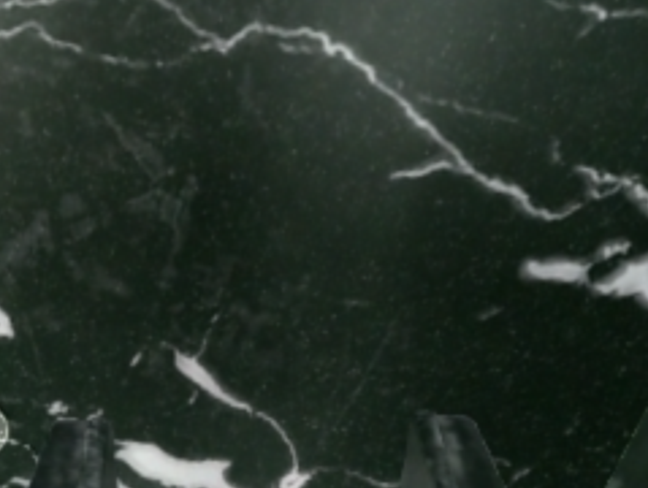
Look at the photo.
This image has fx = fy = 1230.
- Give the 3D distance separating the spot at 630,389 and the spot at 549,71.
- approx 0.071 metres
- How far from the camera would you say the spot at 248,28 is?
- The camera is 0.212 metres from the spot at 248,28.
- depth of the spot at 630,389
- I'd estimate 0.254 metres.
